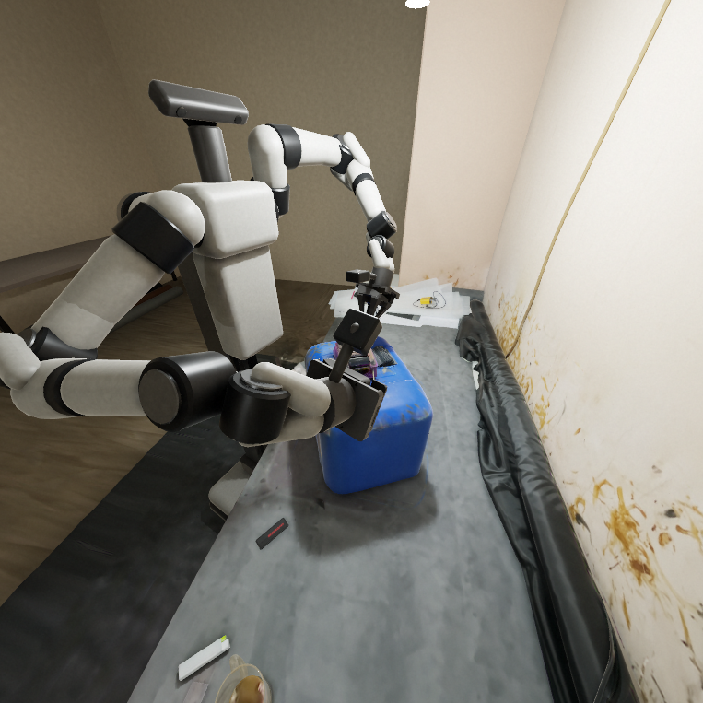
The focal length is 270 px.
Which is closer: the spot at <303, 564>, the spot at <516, 377>? Use a full sentence.
Of the spot at <516, 377> and the spot at <303, 564>, the one nearer the lens is the spot at <303, 564>.

Measure the white stick at pixel <204, 653> to the spot at <156, 535>, straight line. Use a full sentence.
The white stick at pixel <204, 653> and the spot at <156, 535> are 103.2 centimetres apart.

What's the distance to the spot at <156, 535> from the camera position? Use a full sentence.
Seen from the camera, the spot at <156, 535> lies at a depth of 119.0 centimetres.

Which of these two is further from the camera: the white stick at pixel <204, 653>, the spot at <485, 176>? Use a full sentence.
When the white stick at pixel <204, 653> and the spot at <485, 176> are compared by camera distance, the farther is the spot at <485, 176>.

distance camera the spot at <259, 359>
Use a full sentence.
Along the camera's viewing axis, the spot at <259, 359> is 225.2 centimetres out.

How far is the spot at <565, 140> from where the picture was taken? Use a full sentence.
The spot at <565, 140> sits 79.3 centimetres from the camera.

How far does the spot at <287, 520> lie from the point of view of this shot? Use a full sentence.
From where the picture was taken, the spot at <287, 520> is about 60.3 centimetres away.

